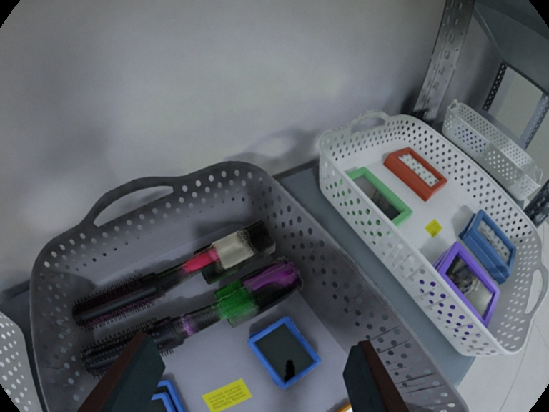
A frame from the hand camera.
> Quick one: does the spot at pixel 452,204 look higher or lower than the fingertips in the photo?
Higher.
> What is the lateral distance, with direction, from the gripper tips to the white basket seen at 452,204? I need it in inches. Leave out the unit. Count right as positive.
12.3
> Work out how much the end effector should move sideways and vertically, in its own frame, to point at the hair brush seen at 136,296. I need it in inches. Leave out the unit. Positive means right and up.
[-4.6, -1.8]
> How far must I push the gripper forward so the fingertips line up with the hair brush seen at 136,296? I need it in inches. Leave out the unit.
3.2
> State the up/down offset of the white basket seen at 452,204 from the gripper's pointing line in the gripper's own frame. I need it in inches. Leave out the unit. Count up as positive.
0.3
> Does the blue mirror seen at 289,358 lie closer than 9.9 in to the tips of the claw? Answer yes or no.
Yes.
